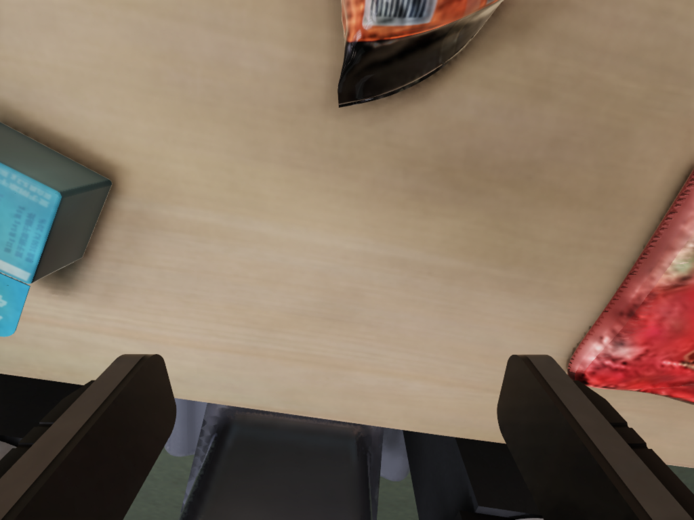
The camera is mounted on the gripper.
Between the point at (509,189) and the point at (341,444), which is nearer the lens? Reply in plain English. the point at (509,189)
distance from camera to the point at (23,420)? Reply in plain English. It's 28.8 cm away.
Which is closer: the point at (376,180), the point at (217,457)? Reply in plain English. The nearer one is the point at (376,180).
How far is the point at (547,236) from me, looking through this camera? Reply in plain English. Around 20.7 cm.
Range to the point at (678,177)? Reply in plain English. About 19.4 cm from the camera.
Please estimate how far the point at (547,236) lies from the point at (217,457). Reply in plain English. About 41.7 cm apart.
